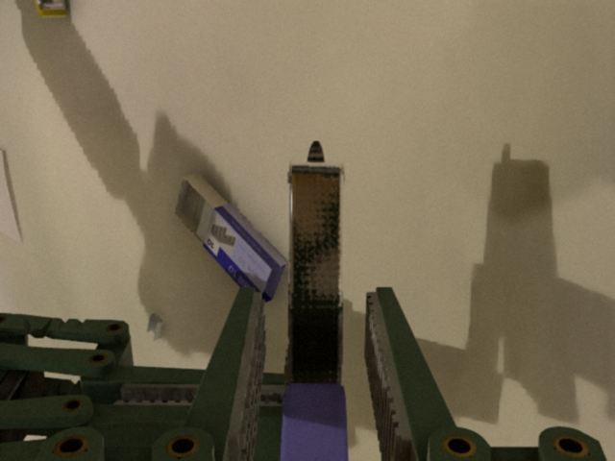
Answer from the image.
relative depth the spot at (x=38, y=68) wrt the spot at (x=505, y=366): 0.22 metres.
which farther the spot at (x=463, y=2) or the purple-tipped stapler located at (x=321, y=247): The spot at (x=463, y=2).
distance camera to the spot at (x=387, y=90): 0.25 metres.
